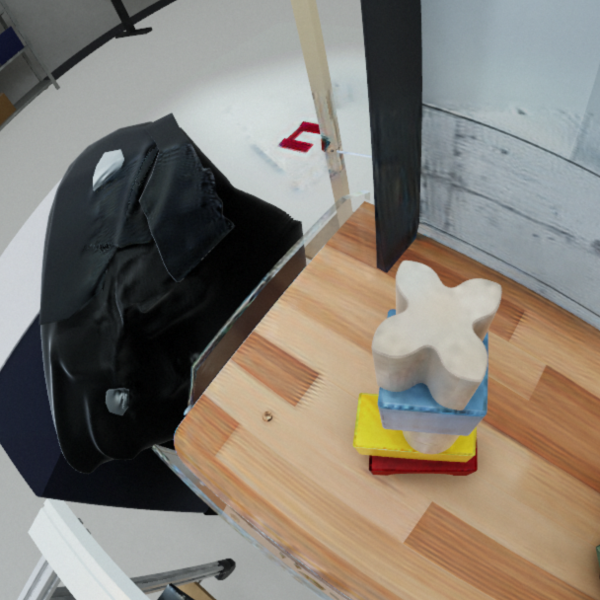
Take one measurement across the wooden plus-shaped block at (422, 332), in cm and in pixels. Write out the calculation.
Real size ≈ 2.3 cm
Opposite edges: (382, 322), (485, 348)
Size in the image = √((485 − 382)² + (348 − 322)²) = 106 px
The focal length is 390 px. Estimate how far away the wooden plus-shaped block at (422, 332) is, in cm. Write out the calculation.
Depth = focal length × real size ÷ size in the image = 390 × 2.3 ÷ 106 = 8.5 cm
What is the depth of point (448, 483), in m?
0.226
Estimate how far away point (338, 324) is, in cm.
28.0
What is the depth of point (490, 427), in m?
0.235
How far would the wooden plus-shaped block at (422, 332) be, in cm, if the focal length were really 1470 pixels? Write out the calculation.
Depth = focal length × real size ÷ size in the image = 1470 × 2.3 ÷ 106 = 31.9 cm
